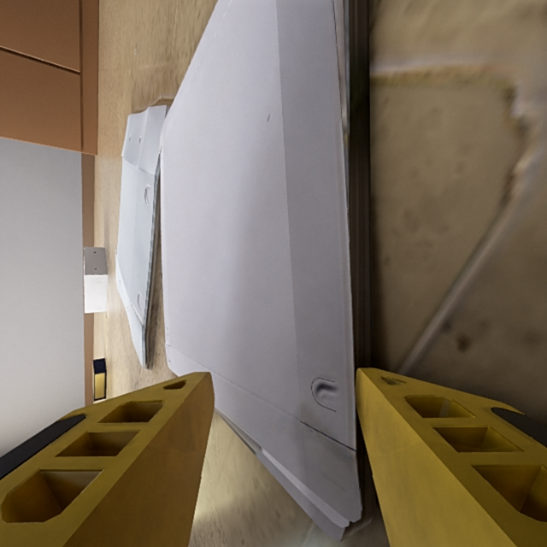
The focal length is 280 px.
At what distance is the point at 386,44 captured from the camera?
0.316 feet

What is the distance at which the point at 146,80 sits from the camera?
43.9 centimetres

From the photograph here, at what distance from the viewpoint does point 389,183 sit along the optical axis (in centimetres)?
9.6

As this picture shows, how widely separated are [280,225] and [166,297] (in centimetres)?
21.1

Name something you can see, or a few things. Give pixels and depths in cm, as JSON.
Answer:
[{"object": "small box", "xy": [97, 391], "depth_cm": 128.0}, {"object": "lid blank", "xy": [246, 305], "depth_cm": 14.1}, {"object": "flattened white box", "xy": [138, 214], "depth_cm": 38.9}]

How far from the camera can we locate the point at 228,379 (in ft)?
0.527

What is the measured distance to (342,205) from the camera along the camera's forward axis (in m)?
0.095

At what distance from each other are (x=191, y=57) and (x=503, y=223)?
303 mm

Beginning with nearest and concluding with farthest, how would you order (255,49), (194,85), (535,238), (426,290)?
(535,238), (426,290), (255,49), (194,85)

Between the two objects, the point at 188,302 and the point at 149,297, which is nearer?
the point at 188,302

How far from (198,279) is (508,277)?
6.72 inches

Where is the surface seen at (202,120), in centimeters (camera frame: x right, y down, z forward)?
(-4.8, -10.2, 18.9)

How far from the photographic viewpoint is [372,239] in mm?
102

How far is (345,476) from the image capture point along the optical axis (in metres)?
0.091

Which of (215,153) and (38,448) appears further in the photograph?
(215,153)

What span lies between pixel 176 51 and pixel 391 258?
13.53 inches

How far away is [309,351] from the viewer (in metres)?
0.103

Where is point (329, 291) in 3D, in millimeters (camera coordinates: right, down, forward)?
(19, 6, 97)
